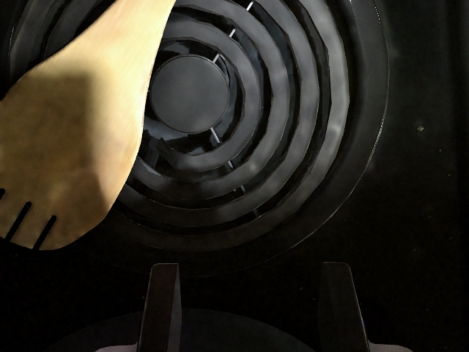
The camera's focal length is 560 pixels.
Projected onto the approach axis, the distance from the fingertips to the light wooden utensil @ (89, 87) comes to 103 millimetres.
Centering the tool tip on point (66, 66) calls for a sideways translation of 74 millimetres to the left.
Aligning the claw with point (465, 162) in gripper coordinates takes 110 millimetres to the right and 27 millimetres down.
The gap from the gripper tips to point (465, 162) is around 167 millimetres.
